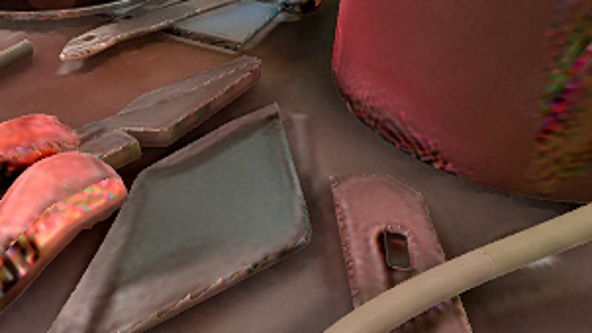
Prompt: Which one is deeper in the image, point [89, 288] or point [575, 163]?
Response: Point [575, 163] is more distant.

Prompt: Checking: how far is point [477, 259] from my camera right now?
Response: Maybe 0.080 m.

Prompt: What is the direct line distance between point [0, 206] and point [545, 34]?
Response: I'd say 0.122 m.

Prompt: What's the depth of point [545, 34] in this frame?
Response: Maybe 0.081 m.

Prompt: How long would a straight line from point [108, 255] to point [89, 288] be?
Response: Roughly 0.009 m in a straight line.

